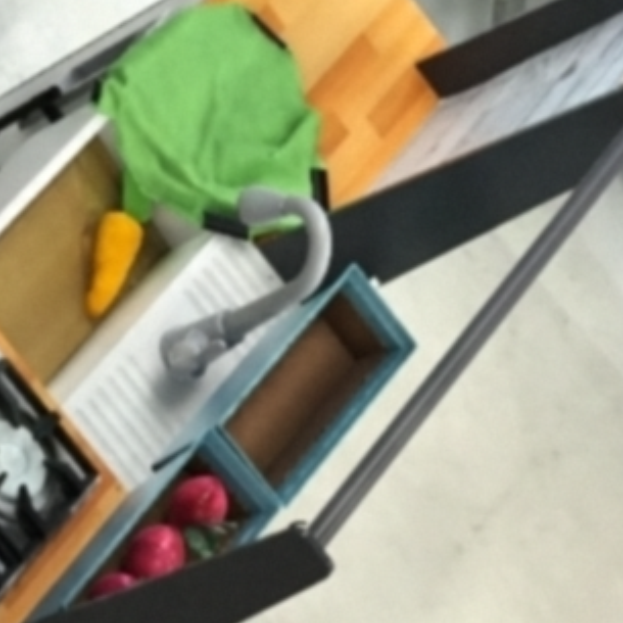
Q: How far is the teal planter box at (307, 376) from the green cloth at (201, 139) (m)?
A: 0.29 meters
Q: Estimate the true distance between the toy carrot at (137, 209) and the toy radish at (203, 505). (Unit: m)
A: 0.48 meters
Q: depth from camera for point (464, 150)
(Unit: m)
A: 4.33 meters
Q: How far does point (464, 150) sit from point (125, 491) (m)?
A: 0.50 meters
